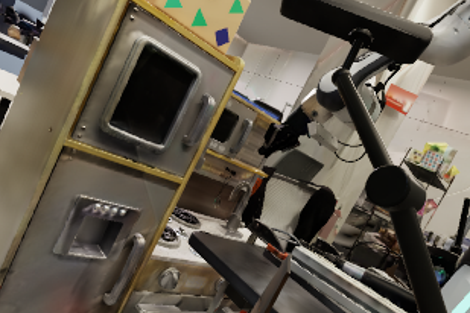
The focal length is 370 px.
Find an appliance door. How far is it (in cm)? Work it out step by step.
Position in the image: (160, 93)
Edge pixels: (128, 157), (182, 36)
Apparent size = √((182 − 128)² + (157 − 36)²) = 133 px
Physical size ≈ 23.9 cm
Distance from the camera = focal length × physical size / apparent size = 370 × 23.9 / 133 = 66.5 cm
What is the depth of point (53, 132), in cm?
62.8
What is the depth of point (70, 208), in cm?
67.2
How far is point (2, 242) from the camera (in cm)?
66.9
